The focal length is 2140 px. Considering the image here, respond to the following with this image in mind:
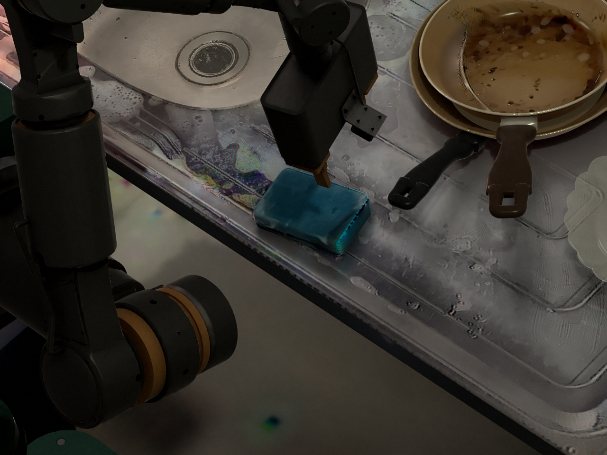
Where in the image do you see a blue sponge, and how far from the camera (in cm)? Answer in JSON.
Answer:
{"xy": [330, 214], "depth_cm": 223.4}

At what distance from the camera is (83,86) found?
5.661 feet

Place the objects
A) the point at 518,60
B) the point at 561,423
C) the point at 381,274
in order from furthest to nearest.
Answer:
1. the point at 518,60
2. the point at 381,274
3. the point at 561,423

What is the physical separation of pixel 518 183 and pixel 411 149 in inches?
8.16

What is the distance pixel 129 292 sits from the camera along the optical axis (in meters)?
1.886

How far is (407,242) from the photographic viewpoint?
2229mm

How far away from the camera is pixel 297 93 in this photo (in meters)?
2.033

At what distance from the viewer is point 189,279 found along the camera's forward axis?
1.898 m

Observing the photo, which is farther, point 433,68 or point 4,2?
point 433,68

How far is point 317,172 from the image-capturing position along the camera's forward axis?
2.098 metres

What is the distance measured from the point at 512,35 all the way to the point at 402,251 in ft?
1.048

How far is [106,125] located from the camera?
240.4cm

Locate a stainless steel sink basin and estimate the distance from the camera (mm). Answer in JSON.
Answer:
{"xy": [201, 108], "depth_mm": 2398}

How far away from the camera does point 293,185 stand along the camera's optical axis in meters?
2.268

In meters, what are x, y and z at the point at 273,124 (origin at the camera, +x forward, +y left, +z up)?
(2.053, 0.028, 0.098)

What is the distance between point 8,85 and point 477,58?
0.539m

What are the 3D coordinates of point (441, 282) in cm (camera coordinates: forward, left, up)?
(218.8, -14.1, -5.6)

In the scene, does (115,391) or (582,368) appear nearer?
(115,391)

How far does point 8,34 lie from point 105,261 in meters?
0.805
